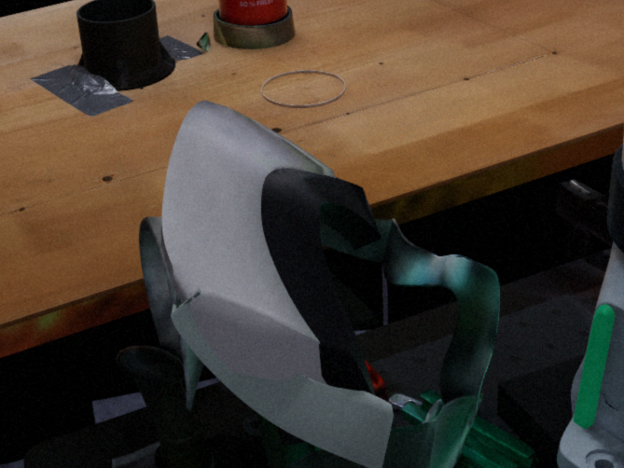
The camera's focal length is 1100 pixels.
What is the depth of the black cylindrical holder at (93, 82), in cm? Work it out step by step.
True size: about 12.9 cm
Edges: (50, 92), (157, 19)
Size in the image = sqrt((157 - 50)^2 + (92 - 19)^2) = 130 px
Depth = focal length * true size / size in the image = 1100 * 12.9 / 130 = 109.2 cm
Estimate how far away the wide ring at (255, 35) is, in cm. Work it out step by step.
True size: about 8.5 cm
Edges: (213, 29), (294, 26)
Size in the image = sqrt((294 - 213)^2 + (29 - 26)^2) = 81 px
Depth = focal length * true size / size in the image = 1100 * 8.5 / 81 = 115.4 cm
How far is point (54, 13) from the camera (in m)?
1.301
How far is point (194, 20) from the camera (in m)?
1.236
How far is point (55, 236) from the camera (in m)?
0.850
